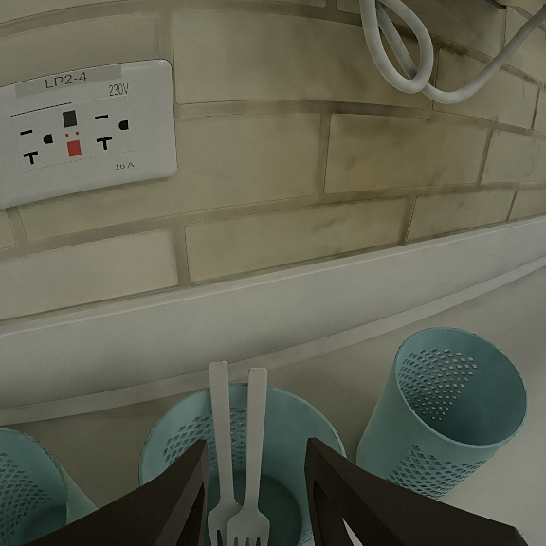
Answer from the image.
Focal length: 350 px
Tell the distance of the fingers tips to the white wall socket at pixel (61, 152). Roughly is fine.

18 cm

For the blue mesh cup at pixel (478, 430), what's the left/right correction for the gripper? Roughly is fine.

17 cm to the right

Is the cable at pixel (395, 6) inside 33 cm of the manipulator's finger tips?

Yes

right of the claw: the point at (16, 322)?

No

Determine how far the end effector tips are from the white fork at pixel (225, 514). Roughly is fine.

11 cm

In the wrist-mounted camera's picture, how far above or below the tool's aim does the point at (428, 184) appear? Roughly is fine.

10 cm up

By how much should the gripper move forward to bring its tips level with the blue mesh cup at pixel (478, 430)? Roughly is fine.

8 cm

